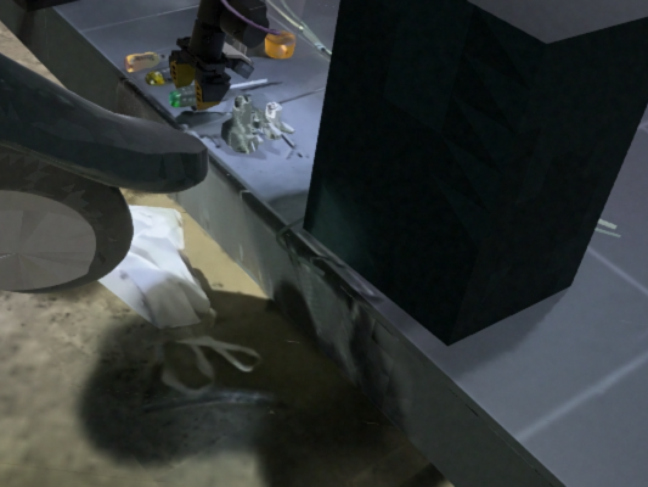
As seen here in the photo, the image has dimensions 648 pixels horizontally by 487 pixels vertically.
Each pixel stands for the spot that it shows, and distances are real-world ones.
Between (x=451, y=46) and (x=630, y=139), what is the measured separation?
0.31m

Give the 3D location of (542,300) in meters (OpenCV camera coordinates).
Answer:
(0.317, 0.082, 1.351)

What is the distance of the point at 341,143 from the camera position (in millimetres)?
1265

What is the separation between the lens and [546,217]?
1201 millimetres

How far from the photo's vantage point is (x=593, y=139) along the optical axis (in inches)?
45.45

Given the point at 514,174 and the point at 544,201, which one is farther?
the point at 544,201

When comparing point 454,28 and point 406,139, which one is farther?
point 406,139

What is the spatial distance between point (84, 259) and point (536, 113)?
68.0 cm

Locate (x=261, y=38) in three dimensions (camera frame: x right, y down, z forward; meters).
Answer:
(-0.101, -0.333, 1.508)

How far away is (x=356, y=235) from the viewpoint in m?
1.31

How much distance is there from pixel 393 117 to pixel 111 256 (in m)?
0.46

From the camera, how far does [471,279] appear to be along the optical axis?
117.5cm

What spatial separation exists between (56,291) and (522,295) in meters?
0.70

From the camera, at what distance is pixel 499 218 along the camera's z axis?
112.6 centimetres

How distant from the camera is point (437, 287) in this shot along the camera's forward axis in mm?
1224

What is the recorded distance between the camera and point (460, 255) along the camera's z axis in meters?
1.17

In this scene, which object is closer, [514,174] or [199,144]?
[514,174]
